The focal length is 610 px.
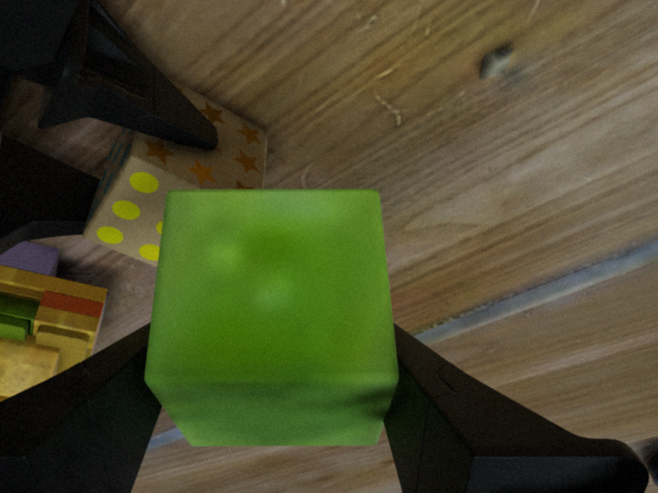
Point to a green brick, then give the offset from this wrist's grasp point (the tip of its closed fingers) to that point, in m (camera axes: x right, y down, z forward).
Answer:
(14, 320), offset (-0.151, 0.016, 0.143)

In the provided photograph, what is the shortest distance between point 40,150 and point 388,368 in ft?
0.76

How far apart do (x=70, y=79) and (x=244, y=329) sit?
0.328 ft

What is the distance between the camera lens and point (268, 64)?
0.25 metres

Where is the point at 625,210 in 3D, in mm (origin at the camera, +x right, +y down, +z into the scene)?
(155, -19, 325)

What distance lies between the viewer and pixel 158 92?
0.23 metres

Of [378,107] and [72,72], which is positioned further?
[378,107]

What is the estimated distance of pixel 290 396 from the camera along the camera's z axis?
0.13 metres

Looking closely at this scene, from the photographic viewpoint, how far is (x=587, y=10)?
0.783 feet

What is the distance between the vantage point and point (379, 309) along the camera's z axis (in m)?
0.14

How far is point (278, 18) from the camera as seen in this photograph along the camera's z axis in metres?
0.24

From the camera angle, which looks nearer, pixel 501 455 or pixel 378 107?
pixel 501 455

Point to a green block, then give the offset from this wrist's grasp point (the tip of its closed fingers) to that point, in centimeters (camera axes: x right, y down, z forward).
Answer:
[304, 292], offset (0.8, -1.2, -3.0)

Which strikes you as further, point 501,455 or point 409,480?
point 409,480

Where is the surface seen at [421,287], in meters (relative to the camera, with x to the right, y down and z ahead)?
(0.056, 0.025, 0.375)

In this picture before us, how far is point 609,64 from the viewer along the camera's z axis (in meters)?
0.26

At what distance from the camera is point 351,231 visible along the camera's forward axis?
0.15 metres

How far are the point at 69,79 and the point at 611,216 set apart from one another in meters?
0.27
